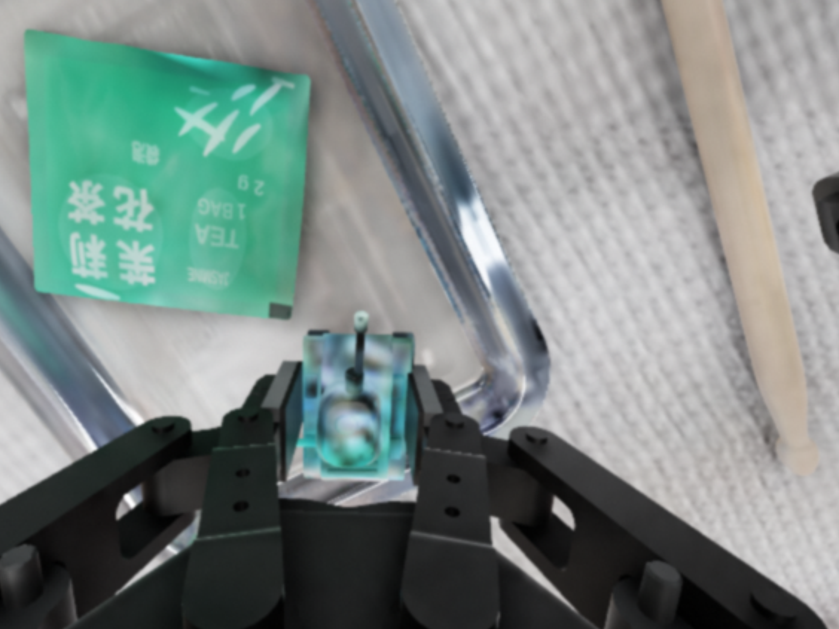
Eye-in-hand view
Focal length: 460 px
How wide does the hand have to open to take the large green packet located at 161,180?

Roughly 10.0 centimetres.

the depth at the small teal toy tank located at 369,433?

Roughly 13.6 centimetres.

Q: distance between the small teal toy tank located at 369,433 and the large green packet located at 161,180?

Roughly 11.7 centimetres.

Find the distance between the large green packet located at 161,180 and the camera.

Roughly 16.8 centimetres.

